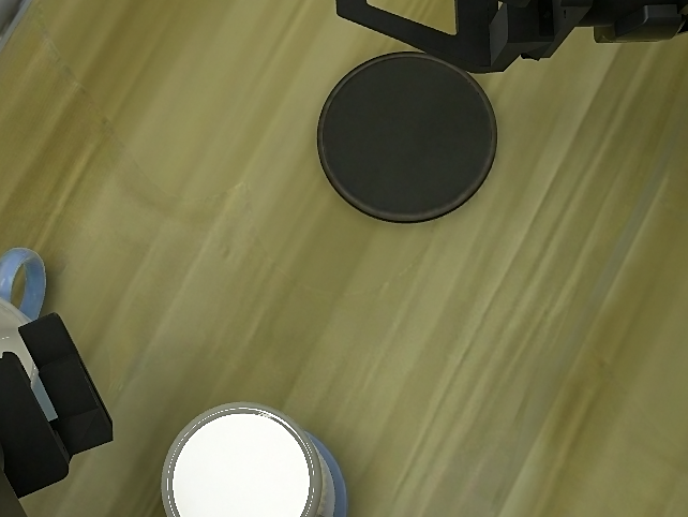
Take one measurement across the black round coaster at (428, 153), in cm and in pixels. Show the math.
Real size: about 11.0 cm
Opposite edges: (326, 98), (486, 178)
Size in pixels = sqrt((486 - 326)^2 + (178 - 98)^2) = 179 px
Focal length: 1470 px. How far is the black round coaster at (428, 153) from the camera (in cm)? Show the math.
Depth = focal length * real size / size in pixels = 1470 * 11.0 / 179 = 90.3 cm
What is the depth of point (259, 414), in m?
0.770
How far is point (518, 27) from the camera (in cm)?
66.3
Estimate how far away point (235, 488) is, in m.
0.762
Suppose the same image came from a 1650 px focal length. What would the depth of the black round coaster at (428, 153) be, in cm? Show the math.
Depth = focal length * real size / size in pixels = 1650 * 11.0 / 179 = 101.4 cm
